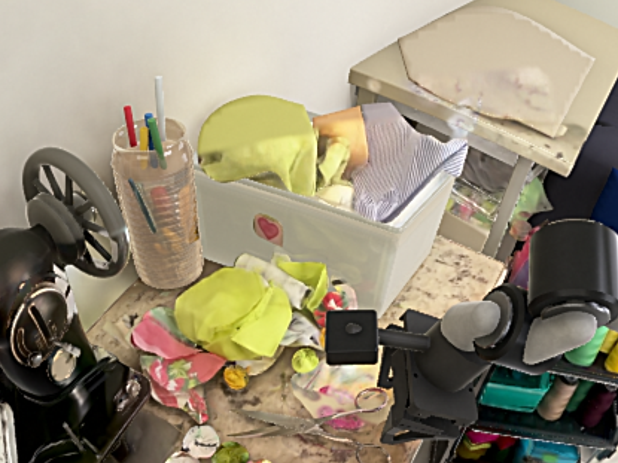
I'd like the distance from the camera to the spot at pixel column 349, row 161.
63.3 cm.
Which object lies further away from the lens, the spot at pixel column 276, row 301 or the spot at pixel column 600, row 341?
The spot at pixel column 600, row 341.
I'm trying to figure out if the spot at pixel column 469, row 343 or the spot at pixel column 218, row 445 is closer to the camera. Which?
The spot at pixel column 469, row 343.
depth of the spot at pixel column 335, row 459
51.9 cm.
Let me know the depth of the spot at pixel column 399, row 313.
66.3 cm.
